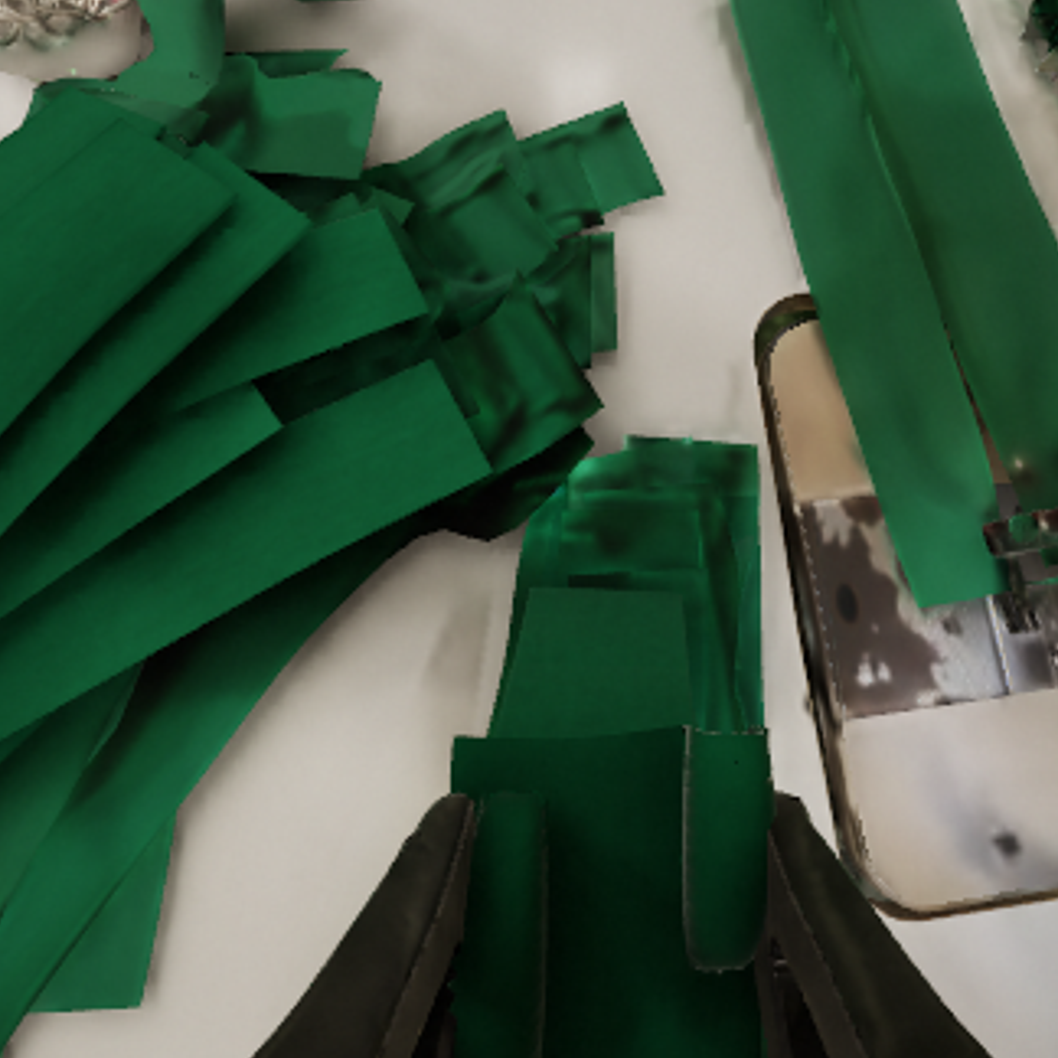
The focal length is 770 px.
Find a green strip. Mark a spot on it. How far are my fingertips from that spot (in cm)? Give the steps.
Where the fingertips would meet: pixel (615, 832), depth ≈ 9.4 cm
Green strip: pixel (573, 977), depth ≈ 9.2 cm
Ahead = object depth − fingertip depth = 9.2 − 9.4 = -0.2 cm
Right of the fingertips ≈ -0.5 cm
Down from the fingertips ≈ 1.6 cm
Distance = √(ahead² + right² + down²) = √((-0.2)² + (-0.5)² + 1.6²) = 1.7 cm
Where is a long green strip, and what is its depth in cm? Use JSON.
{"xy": [899, 181], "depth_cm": 26.9}
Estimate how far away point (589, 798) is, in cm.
9.7
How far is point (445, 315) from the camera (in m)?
0.24
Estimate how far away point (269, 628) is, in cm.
20.6
